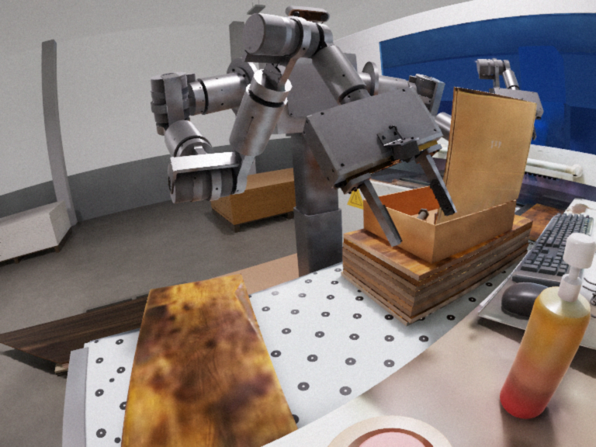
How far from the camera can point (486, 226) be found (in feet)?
2.01

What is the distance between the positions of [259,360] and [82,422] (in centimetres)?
35.5

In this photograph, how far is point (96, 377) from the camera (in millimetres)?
439

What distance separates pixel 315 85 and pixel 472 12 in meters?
1.09

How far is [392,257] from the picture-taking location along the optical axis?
605 millimetres

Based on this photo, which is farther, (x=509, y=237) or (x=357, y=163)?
(x=509, y=237)

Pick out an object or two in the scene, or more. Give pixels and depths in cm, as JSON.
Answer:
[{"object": "pump bottle", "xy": [532, 363], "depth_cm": 19.7}, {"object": "stacked wood panel", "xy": [390, 305], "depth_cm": 61.2}]

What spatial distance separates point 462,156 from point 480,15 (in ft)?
4.24

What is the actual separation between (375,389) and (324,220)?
2.701ft

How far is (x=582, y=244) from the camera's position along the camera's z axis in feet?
0.53

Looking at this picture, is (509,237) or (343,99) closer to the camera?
(343,99)

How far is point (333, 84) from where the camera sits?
35.9 centimetres

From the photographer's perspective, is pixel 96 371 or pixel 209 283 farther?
pixel 209 283

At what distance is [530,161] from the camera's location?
105.3cm

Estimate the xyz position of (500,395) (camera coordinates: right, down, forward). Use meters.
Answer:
(0.230, 0.195, 0.242)

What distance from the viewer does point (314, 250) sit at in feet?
3.68

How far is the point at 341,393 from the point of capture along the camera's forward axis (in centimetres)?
42.5

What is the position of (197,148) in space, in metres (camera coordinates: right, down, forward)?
(-0.220, -0.164, 0.612)
